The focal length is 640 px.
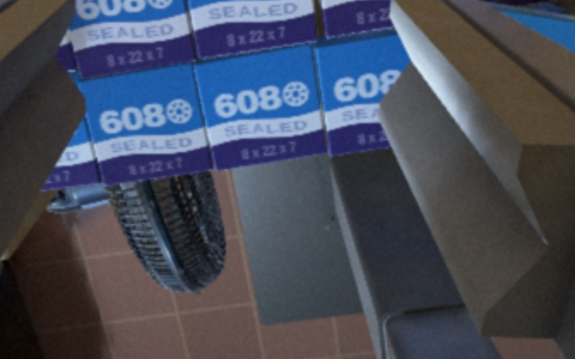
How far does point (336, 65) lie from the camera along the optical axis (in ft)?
0.626

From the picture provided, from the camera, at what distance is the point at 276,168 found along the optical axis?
141.3 cm

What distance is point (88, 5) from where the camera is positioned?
179mm

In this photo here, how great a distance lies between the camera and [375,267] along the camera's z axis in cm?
98.1

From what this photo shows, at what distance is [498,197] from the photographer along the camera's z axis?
0.235 ft

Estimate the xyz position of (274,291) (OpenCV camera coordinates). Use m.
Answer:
(-0.036, 0.263, 1.541)

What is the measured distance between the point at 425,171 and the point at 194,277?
80.9cm

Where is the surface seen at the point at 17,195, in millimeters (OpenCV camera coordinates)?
(-34, 2, 78)

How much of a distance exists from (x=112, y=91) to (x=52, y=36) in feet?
0.335

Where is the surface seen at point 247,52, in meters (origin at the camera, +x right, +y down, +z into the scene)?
(-0.012, -0.038, 0.190)

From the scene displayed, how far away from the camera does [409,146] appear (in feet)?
0.313

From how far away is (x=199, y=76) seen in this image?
190mm

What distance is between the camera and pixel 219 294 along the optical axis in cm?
204.2

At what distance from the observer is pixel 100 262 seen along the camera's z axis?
1972 mm
